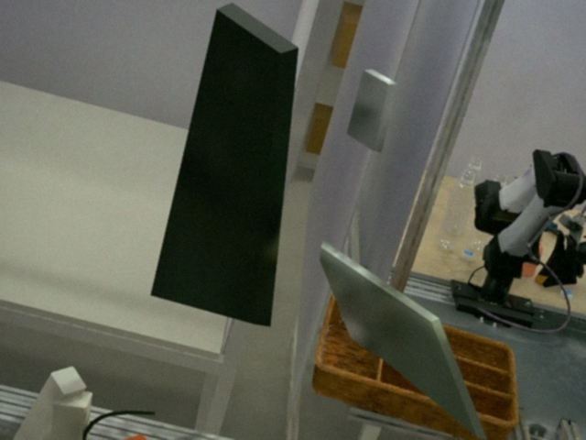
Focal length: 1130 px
Straight-line distance, point x=288, y=356 to the clear bottle seen at x=457, y=217: 1.0 m.
Comparing how far the clear bottle seen at x=457, y=217 and point x=480, y=371 are from the camera, the nearer is point x=480, y=371.
Between point x=492, y=30 and point x=288, y=356, the one closer to the camera is point x=492, y=30.
Point x=544, y=198 is at a depth of 2.4 m.
distance from point x=542, y=406 to point x=563, y=111 is roughly 1.2 m
Relative to the camera, point x=420, y=113 sits at a depth of 2.4 m.
